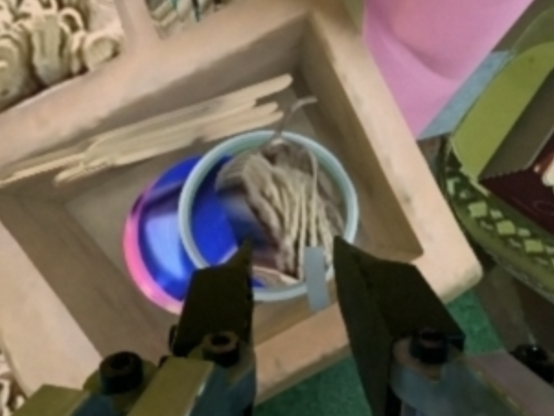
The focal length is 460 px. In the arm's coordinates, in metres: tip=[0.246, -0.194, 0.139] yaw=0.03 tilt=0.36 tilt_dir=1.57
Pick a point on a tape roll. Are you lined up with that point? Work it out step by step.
Tape roll: pixel (245, 138)
Spot straight below the gripper: (278, 239)
Error right in the image ≈ -0.014 m
Error up in the image ≈ 0.050 m
Image right, in the arm's axes = (cos(yaw), sin(yaw)) = (cos(0.03), sin(0.03)) = (1.000, 0.030)
Image up, in the arm's axes = (-sin(yaw), cos(yaw)) = (-0.030, 1.000)
Move = error right × image right + error up × image up = -0.014 × (1.000, 0.030) + 0.050 × (-0.030, 1.000) = (-0.015, 0.050) m
New position = tip + move = (0.246, -0.194) + (-0.015, 0.050) = (0.231, -0.144) m
Length of the move = √((-0.015)² + 0.050²) = 0.052 m
Lined up (within 0.02 m)? 0.052 ≥ 0.02, so no
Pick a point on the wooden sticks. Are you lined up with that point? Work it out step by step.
Wooden sticks: pixel (124, 144)
Spot straight below the gripper: (278, 239)
Error right in the image ≈ -0.063 m
Error up in the image ≈ 0.040 m
Image right, in the arm's axes = (cos(yaw), sin(yaw)) = (cos(0.03), sin(0.03)) = (1.000, 0.030)
Image up, in the arm's axes = (-sin(yaw), cos(yaw)) = (-0.030, 1.000)
Move = error right × image right + error up × image up = -0.063 × (1.000, 0.030) + 0.040 × (-0.030, 1.000) = (-0.064, 0.038) m
New position = tip + move = (0.246, -0.194) + (-0.064, 0.038) = (0.182, -0.156) m
Length of the move = √((-0.064)² + 0.038²) = 0.074 m
Lined up (within 0.02 m)? 0.074 ≥ 0.02, so no
